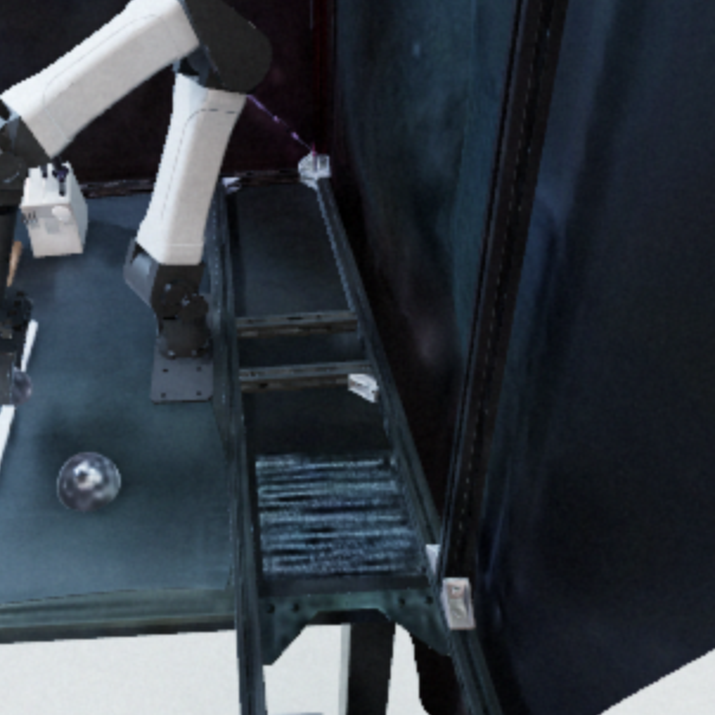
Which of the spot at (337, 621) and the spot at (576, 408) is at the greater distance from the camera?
The spot at (337, 621)
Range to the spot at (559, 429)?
52.6 cm
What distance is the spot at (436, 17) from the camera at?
79.7 cm
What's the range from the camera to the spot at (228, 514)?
74.7 cm
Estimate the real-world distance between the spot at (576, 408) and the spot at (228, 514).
36.9 cm
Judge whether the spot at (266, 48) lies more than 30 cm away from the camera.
Yes
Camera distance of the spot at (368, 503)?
77.3 cm
